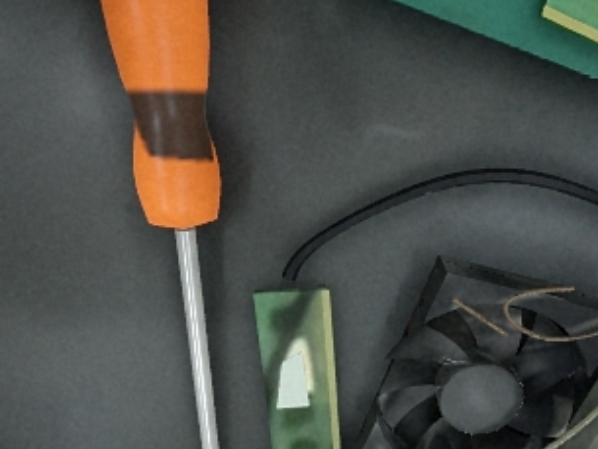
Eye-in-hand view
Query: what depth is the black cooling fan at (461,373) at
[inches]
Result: About 6.9 in.
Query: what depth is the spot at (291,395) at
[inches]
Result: About 7.9 in.
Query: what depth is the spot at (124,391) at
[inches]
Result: About 8.4 in.
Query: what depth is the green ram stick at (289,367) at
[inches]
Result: About 7.8 in.
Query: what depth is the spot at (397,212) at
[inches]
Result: About 7.3 in.
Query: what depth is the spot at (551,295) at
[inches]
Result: About 6.6 in.
